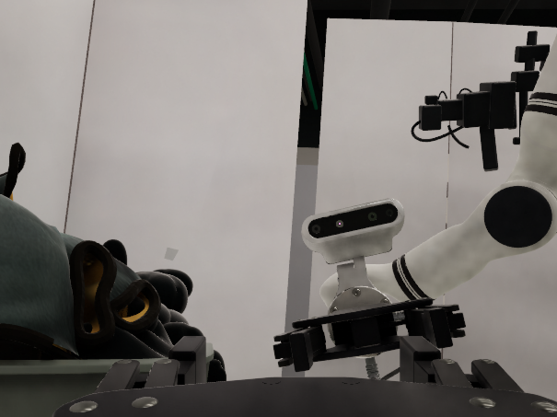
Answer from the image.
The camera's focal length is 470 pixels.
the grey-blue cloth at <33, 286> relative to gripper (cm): 11.1 left, 1.9 up and 4.7 forward
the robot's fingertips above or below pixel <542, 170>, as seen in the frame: below
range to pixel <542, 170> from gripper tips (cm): 40.8
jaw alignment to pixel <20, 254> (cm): 12.0 left and 3.2 up
